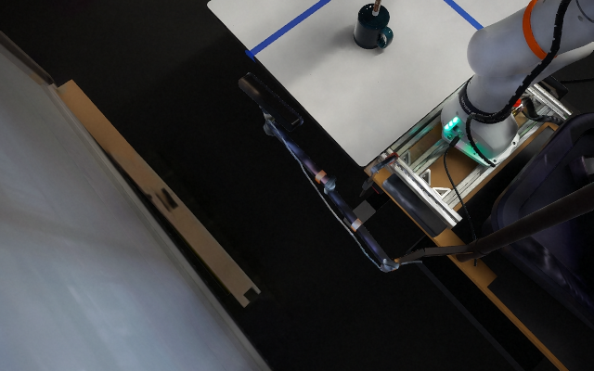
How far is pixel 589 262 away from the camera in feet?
2.822

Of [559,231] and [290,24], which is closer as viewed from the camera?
[559,231]

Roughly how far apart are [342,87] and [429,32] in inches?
13.60

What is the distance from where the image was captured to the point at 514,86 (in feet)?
2.885

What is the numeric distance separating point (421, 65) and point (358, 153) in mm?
362

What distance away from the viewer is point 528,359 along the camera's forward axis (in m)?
1.451

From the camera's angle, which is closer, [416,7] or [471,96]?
[471,96]

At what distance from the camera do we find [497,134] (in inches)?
40.00

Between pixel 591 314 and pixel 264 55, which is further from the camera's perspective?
pixel 264 55

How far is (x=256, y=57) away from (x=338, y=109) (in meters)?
0.314

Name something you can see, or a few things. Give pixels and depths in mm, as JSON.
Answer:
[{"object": "dark teal mug", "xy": [368, 27], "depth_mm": 1166}]

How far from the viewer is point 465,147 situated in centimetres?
108.5

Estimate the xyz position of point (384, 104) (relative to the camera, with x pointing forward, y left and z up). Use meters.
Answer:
(1.196, -0.266, 0.246)

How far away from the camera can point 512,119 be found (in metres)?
1.028

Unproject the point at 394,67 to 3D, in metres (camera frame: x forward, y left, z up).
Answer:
(1.232, -0.306, 0.370)

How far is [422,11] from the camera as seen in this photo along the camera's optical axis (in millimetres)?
1291

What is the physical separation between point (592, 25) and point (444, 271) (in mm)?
1110

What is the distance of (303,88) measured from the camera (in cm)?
121.4
